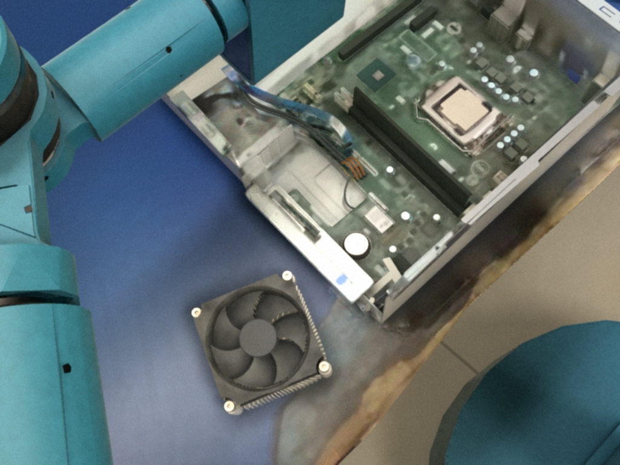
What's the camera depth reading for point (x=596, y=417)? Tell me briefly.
Looks like 39.5 inches.
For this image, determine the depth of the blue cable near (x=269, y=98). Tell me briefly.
The camera is 20.7 inches from the blue cable near (x=269, y=98).
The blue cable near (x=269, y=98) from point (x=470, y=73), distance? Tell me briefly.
That's roughly 7.2 inches.
